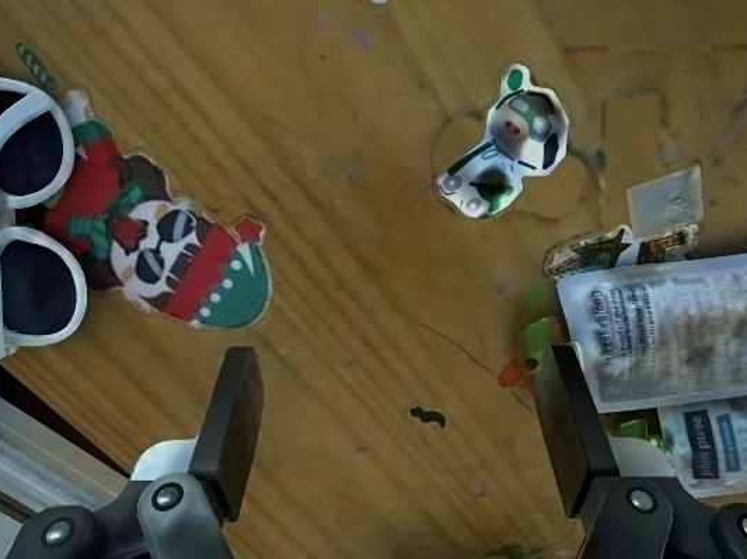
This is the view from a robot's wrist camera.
(1) Compute the distance along the gripper's forward axis from the finger tips to the food pouch at (683, 324).
Solution: 6.7 cm.
(2) The food pouch at (683, 324) - right of the hand or not?
Solution: Yes.
(3) fingertips to the white sunglasses at (42, 285), forward component along the approach axis only?
Solution: 8.3 cm.
(4) Report the distance the surface at (272, 184) lies ahead of the fingertips along the gripper's heading.
Solution: 10.5 cm.
(5) Does the white sunglasses at (42, 285) appear on the left or right relative to the tool tip?
Solution: Left.
